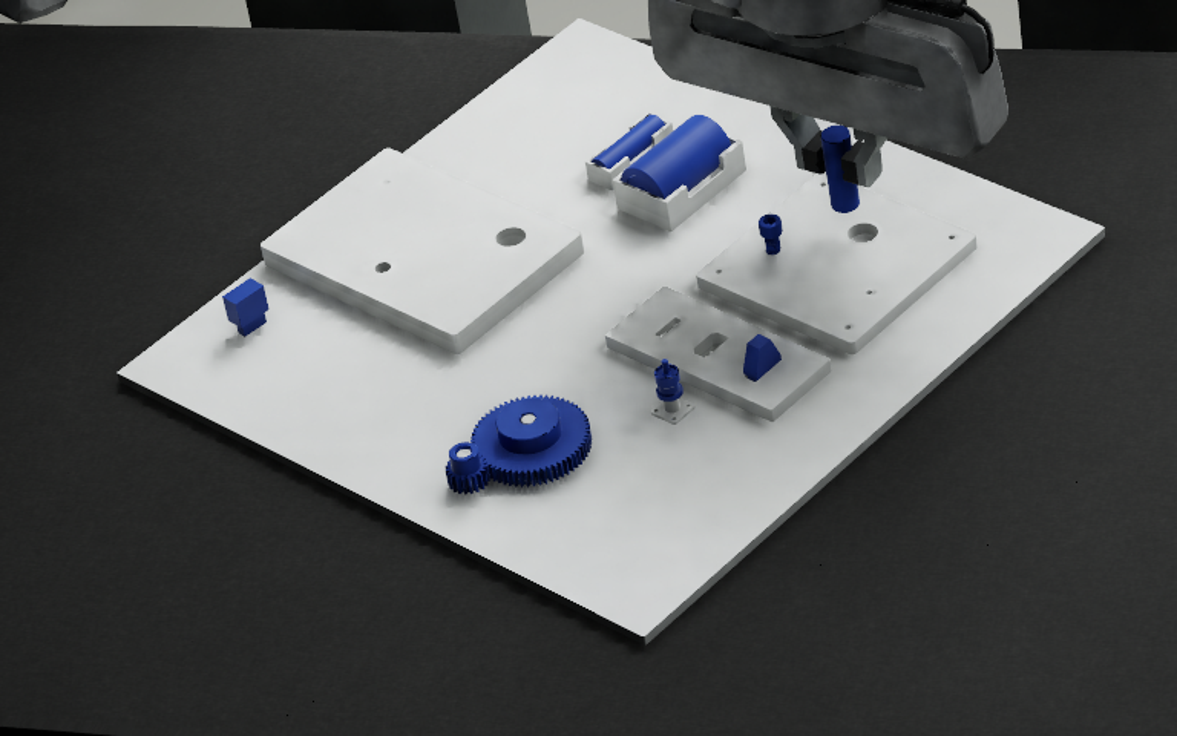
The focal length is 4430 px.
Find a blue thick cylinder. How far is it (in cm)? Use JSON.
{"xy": [691, 161], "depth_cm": 245.0}
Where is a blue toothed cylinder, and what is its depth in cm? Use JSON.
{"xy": [466, 477], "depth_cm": 229.1}
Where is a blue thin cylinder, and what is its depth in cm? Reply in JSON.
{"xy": [630, 141], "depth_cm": 249.1}
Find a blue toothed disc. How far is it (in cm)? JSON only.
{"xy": [558, 422], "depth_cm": 230.2}
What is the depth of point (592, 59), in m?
2.585
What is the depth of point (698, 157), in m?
2.453
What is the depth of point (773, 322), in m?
2.374
